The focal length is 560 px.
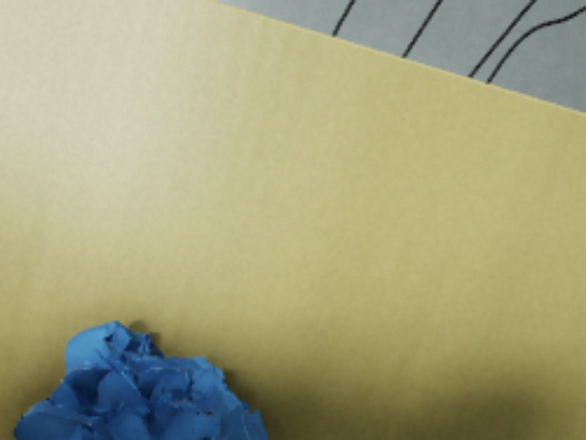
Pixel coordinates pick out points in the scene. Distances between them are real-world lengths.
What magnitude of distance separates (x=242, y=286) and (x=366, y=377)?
0.04 m

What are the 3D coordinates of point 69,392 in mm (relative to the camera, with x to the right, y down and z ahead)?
(-43, 33, 102)

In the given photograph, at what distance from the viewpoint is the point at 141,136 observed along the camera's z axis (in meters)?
0.12

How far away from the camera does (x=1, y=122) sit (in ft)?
0.38

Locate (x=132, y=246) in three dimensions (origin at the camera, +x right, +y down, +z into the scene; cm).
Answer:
(-3.6, 0.6, 12.2)

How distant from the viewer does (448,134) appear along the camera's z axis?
0.421 ft

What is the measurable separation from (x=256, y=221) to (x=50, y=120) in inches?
1.94

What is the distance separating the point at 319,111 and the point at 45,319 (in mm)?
77

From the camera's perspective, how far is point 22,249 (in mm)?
119

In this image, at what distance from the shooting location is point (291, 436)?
0.13 metres

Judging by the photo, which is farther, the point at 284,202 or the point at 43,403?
the point at 284,202

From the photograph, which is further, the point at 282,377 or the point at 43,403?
the point at 282,377

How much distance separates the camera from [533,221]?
0.13m

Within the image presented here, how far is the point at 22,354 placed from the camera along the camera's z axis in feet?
0.40

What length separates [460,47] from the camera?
0.88 m

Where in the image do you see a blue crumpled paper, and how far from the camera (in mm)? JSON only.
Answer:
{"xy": [123, 429], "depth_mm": 105}
